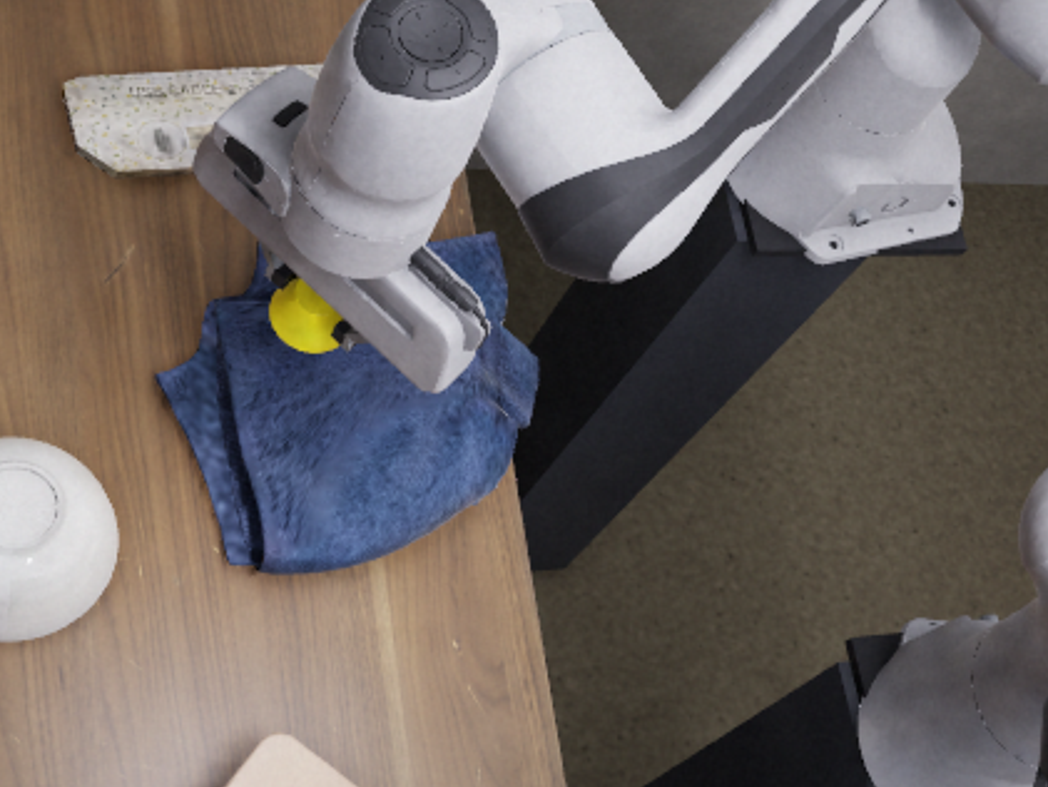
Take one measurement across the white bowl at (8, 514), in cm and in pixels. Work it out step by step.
Actual size ~ 13.1 cm
Edges: (6, 438), (6, 642)
Size in the image = 642 - 438 = 204 px
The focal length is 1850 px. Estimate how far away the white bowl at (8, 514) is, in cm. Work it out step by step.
Depth = focal length * actual size / size in the image = 1850 * 13.1 / 204 = 118.8 cm
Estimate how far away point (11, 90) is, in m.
1.363
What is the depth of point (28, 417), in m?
1.264
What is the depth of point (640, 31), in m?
2.279
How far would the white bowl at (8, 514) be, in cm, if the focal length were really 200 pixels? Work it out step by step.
Depth = focal length * actual size / size in the image = 200 * 13.1 / 204 = 12.8 cm
